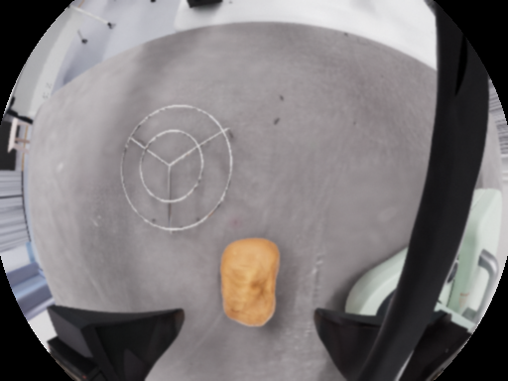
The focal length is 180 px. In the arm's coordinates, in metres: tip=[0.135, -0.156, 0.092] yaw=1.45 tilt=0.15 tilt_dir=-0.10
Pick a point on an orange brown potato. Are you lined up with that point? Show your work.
Orange brown potato: pixel (240, 275)
Going straight down, the gripper lands at: (249, 295)
Error right in the image ≈ -0.006 m
Error up in the image ≈ 0.018 m
Image right, in the arm's axes = (cos(yaw), sin(yaw)) = (cos(1.45), sin(1.45)) = (0.121, 0.993)
Image up, in the arm's axes = (-sin(yaw), cos(yaw)) = (-0.993, 0.121)
Move = error right × image right + error up × image up = -0.006 × (0.121, 0.993) + 0.018 × (-0.993, 0.121) = (-0.019, -0.004) m
Target = tip + move = (0.135, -0.156) + (-0.019, -0.004) = (0.116, -0.160) m
Distance to move = √((-0.019)² + (-0.004)²) = 0.019 m
Lined up (within 0.02 m)? 0.019 < 0.02, so yes
